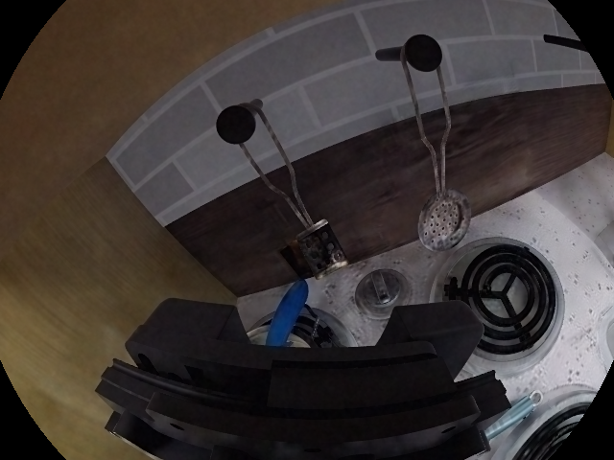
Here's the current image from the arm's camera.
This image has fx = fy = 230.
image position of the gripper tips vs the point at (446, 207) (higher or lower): lower
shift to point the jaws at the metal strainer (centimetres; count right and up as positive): (10.4, 6.4)
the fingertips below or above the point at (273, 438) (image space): above
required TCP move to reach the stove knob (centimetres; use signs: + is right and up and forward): (6.0, 0.5, 5.0)
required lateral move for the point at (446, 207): right
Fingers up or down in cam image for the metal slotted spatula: up
